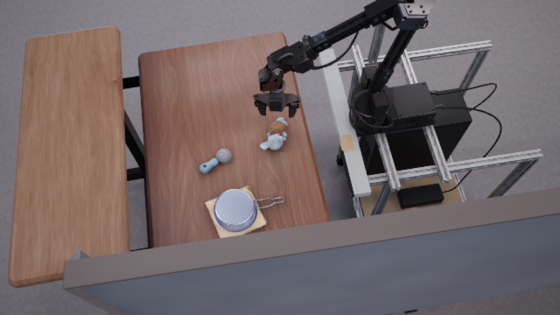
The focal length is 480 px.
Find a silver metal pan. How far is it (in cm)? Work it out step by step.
Location: (240, 212)
Edges: (243, 229), (250, 195)
Span in the image = √((250 − 243)² + (229 − 195)²) = 35 px
Real span ≈ 7.6 cm
Depth = focal length × real span / span in the image = 480 × 7.6 / 35 = 104.2 cm
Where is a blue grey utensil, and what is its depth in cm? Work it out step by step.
Location: (225, 157)
Edges: (199, 168), (230, 152)
Span in the image = √((230 − 199)² + (168 − 152)²) = 35 px
Real span ≈ 8.1 cm
Depth = focal length × real span / span in the image = 480 × 8.1 / 35 = 111.1 cm
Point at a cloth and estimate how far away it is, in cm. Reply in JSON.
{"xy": [260, 216], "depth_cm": 106.4}
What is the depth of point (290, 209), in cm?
107.9
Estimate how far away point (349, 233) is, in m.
0.814
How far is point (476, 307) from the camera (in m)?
1.584
